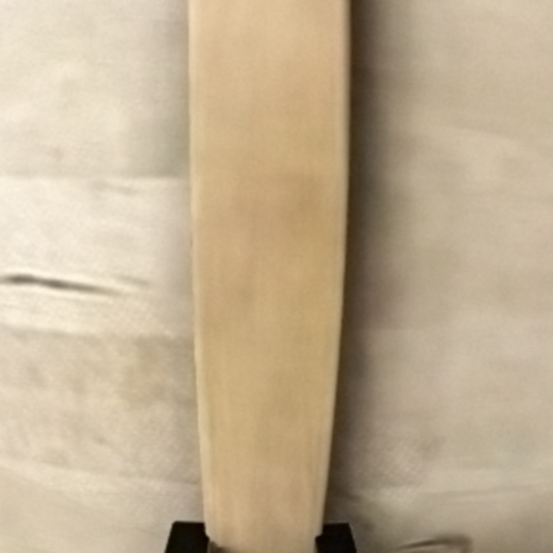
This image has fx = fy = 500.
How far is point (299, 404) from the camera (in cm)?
7.5
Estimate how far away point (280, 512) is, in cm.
7.6
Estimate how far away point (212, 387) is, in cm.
7.5
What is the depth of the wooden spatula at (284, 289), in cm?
7.3
